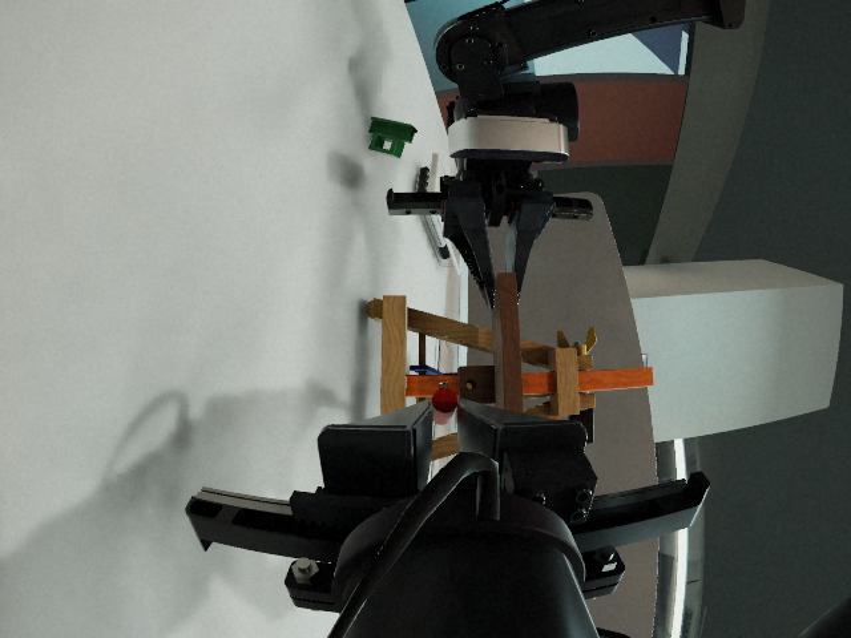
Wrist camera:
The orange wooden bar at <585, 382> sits 146 mm from the gripper's fingertips.
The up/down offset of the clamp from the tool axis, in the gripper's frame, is 185 mm up.
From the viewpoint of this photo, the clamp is 323 mm away.
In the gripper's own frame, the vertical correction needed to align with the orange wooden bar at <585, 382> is 25 mm down.
